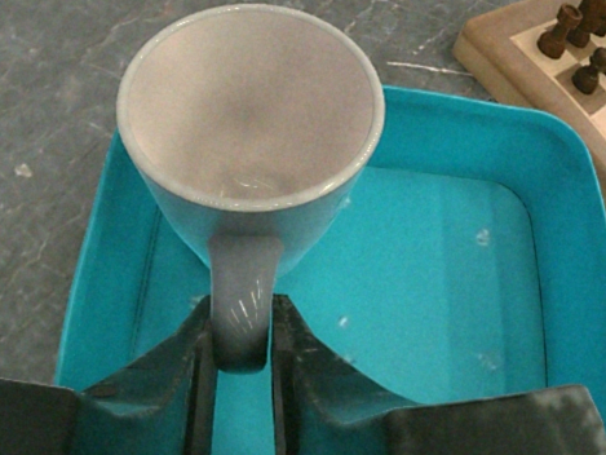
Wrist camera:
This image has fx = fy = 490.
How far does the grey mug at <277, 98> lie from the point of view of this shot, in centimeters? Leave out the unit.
16.9
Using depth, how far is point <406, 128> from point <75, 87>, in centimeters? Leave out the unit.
17.0
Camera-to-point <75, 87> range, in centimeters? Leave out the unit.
23.5
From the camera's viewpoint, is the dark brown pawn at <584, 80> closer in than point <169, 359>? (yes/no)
no
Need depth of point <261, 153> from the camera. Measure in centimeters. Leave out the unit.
19.3
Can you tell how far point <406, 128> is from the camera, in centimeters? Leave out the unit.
20.2
